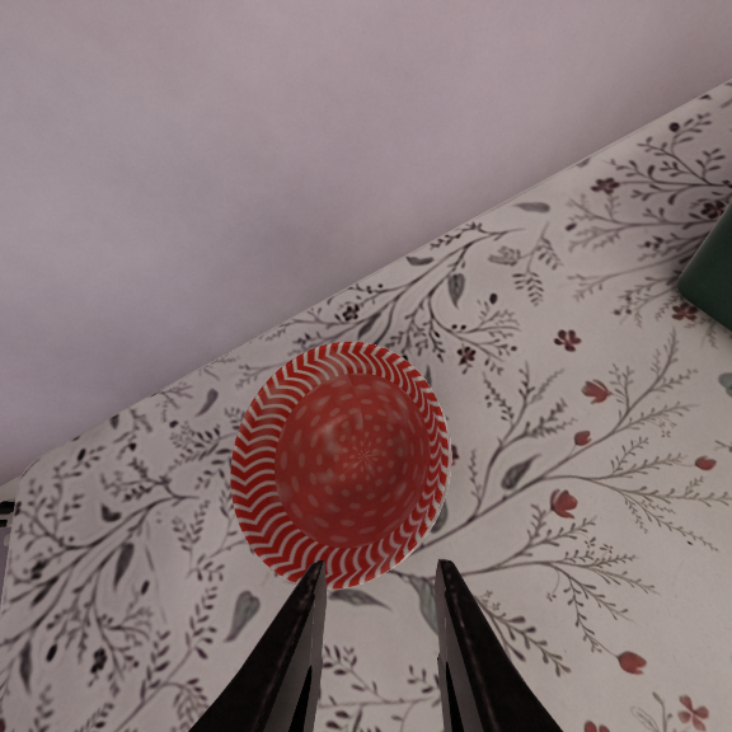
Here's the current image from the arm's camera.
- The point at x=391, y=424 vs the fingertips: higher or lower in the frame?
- higher
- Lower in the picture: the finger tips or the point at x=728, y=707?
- the point at x=728, y=707
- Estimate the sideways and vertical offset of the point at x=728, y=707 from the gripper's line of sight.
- 15.5cm to the right and 11.0cm down
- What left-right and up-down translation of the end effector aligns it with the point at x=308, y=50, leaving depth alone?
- 3.9cm to the left and 18.2cm up
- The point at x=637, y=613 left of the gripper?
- no
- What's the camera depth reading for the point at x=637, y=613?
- 16.3cm
